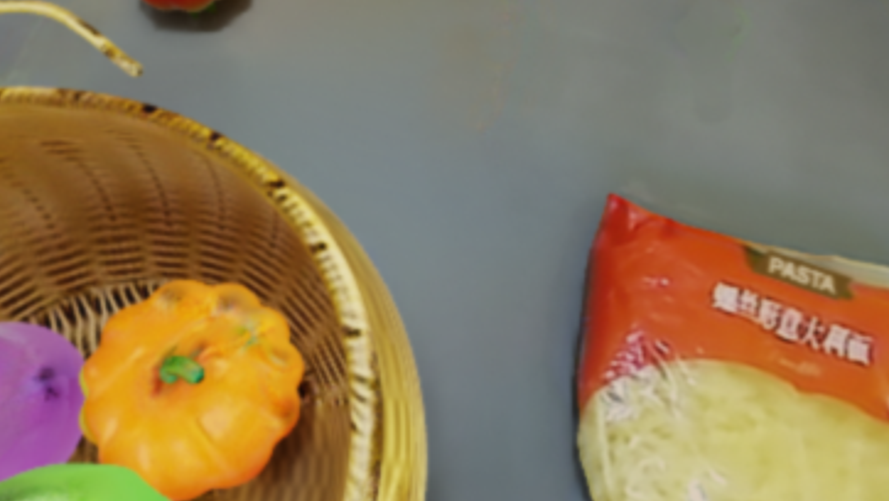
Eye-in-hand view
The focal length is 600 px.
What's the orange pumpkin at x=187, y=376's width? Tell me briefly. The estimated width of the orange pumpkin at x=187, y=376 is 8.0 centimeters.
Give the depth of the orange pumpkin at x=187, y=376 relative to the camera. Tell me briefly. The range from the camera to the orange pumpkin at x=187, y=376 is 19.7 centimeters.
